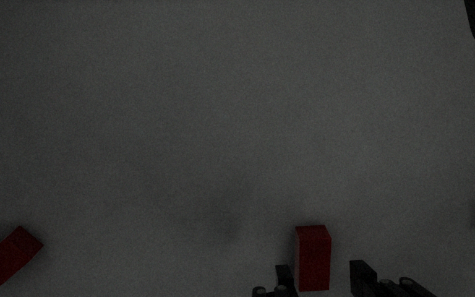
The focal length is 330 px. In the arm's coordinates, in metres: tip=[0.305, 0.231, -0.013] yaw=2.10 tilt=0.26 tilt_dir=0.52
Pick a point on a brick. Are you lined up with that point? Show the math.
Brick: pixel (310, 255)
Spot straight below the gripper: (310, 253)
Offset right in the picture ~ 0.000 m
Offset up in the picture ~ -0.002 m
Picture right, in the arm's axes = (cos(yaw), sin(yaw)) = (cos(2.10), sin(2.10)) = (-0.505, 0.863)
Picture up, in the arm's axes = (-sin(yaw), cos(yaw)) = (-0.863, -0.505)
Move = offset right * picture right + offset up * picture up = 0.000 * (-0.505, 0.863) + (-0.002) * (-0.863, -0.505) = (0.002, 0.001) m
Goal = tip + move = (0.305, 0.231) + (0.002, 0.001) = (0.307, 0.232) m
Distance to move = sqrt(0.002**2 + 0.001**2) = 0.002 m
Lined up (within 0.02 m)? 0.002 < 0.02, so yes
